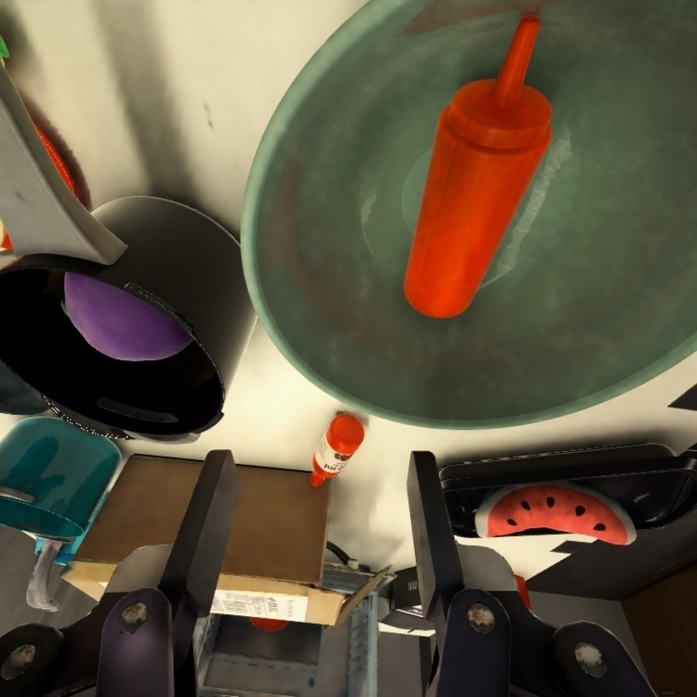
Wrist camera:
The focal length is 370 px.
distance camera to the red bottle located at x=501, y=156 ... 11 cm
distance camera to the plush watermelon slice located at x=588, y=511 ... 33 cm
the spot at pixel x=546, y=406/the spot at pixel x=633, y=160 farther from lens ... the spot at pixel x=546, y=406
the spot at pixel x=67, y=262 z distance from camera ... 14 cm
the spot at pixel x=517, y=251 vs the spot at pixel x=591, y=629 depth delta ... 12 cm
the plush watermelon slice located at x=588, y=511 / the red bottle located at x=501, y=156 distance ... 35 cm
Euclidean distance the spot at pixel x=633, y=160 to the spot at pixel x=546, y=406 ... 10 cm
camera proximity the spot at pixel x=413, y=523 vs the spot at pixel x=61, y=485 ... the spot at pixel x=413, y=523
